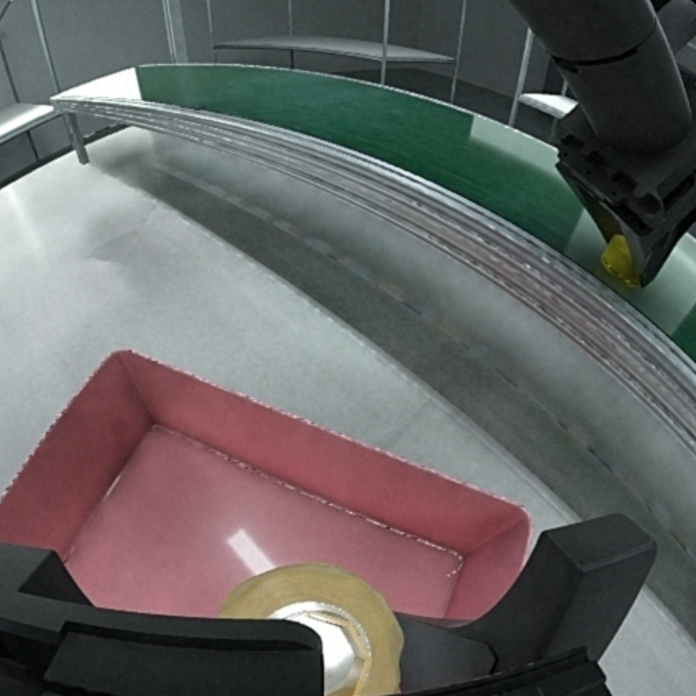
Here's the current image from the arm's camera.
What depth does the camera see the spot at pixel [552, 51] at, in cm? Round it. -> Around 12 cm.
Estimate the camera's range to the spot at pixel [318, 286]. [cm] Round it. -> Estimated at 48 cm.
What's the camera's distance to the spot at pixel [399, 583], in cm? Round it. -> Roughly 26 cm from the viewpoint.
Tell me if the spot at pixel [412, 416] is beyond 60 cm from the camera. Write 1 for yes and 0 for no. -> 0
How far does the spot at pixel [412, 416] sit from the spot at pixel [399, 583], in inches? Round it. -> Roughly 6 in in a straight line.
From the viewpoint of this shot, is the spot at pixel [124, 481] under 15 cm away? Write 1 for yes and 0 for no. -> 0
